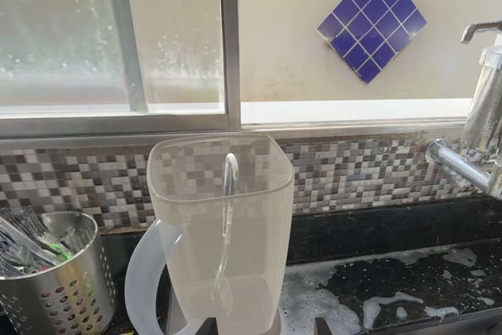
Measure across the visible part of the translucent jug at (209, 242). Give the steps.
Real span ~ 15.1 cm
Endpoints: (142, 236), (287, 251)
Apparent span = sqrt((287 - 142)**2 + (251 - 236)**2) = 146 px
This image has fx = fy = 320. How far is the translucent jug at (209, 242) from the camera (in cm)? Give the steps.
Depth = focal length * real span / apparent span = 320 * 15.1 / 146 = 33.1 cm
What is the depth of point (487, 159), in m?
0.447
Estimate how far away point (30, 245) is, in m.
0.372
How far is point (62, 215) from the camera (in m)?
0.412
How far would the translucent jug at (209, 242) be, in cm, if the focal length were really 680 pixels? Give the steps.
Depth = focal length * real span / apparent span = 680 * 15.1 / 146 = 70.3 cm
